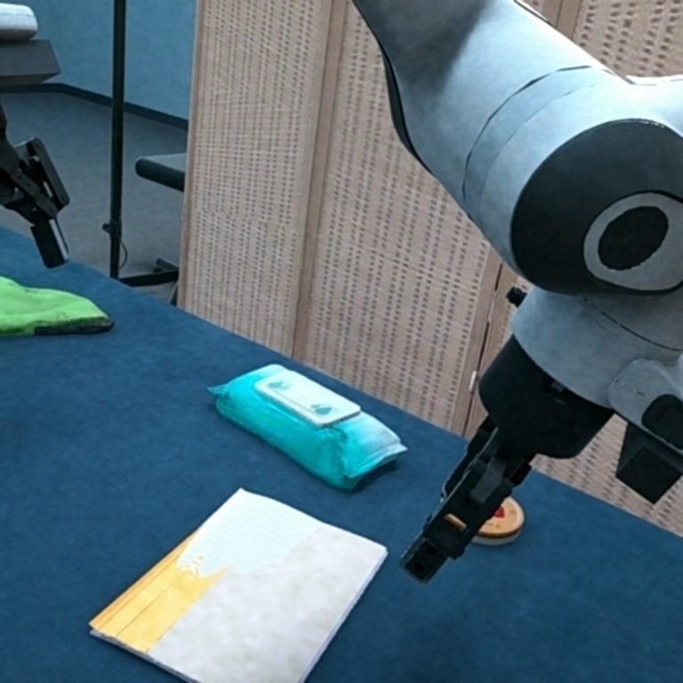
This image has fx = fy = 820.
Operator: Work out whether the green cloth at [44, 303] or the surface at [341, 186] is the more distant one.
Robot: the surface at [341, 186]
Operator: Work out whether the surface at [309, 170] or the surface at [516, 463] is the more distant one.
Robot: the surface at [309, 170]
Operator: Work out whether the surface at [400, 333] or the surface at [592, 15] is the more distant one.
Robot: the surface at [400, 333]
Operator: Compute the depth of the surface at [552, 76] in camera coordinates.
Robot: 361 mm
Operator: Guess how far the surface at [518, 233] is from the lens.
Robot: 354 mm
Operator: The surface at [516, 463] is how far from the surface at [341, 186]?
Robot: 1174 mm
